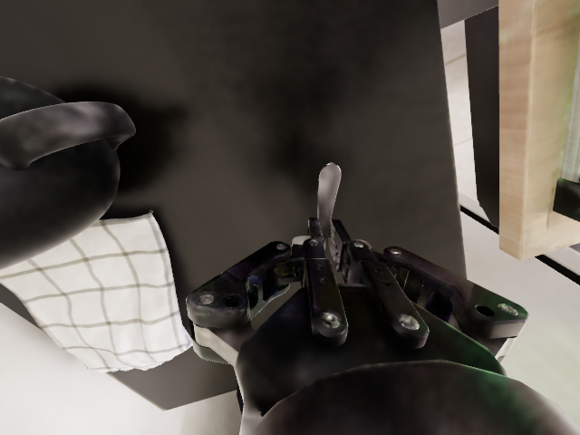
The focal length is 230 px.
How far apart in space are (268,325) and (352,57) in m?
0.18

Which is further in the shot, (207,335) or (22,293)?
(22,293)

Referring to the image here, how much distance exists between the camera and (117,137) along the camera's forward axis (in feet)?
0.53

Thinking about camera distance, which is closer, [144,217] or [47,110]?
[47,110]

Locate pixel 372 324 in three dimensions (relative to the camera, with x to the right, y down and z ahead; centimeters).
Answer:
(2.9, 3.8, 8.0)

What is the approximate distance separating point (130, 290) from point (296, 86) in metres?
0.26

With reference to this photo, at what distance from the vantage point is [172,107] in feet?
0.57

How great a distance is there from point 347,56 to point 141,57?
0.478 ft

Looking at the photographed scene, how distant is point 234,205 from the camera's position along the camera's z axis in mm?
215

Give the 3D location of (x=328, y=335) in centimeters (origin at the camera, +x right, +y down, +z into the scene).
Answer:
(1.2, 3.6, 6.8)

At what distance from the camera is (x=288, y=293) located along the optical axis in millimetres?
270

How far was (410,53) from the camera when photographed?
0.16m

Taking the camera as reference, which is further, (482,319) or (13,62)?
(13,62)

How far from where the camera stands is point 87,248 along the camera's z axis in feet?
0.70

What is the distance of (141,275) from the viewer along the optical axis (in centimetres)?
23.4

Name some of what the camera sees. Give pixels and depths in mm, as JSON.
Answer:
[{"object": "spoon", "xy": [333, 175], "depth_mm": 151}]

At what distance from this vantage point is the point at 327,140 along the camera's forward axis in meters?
0.19

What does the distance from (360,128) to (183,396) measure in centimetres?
46.7
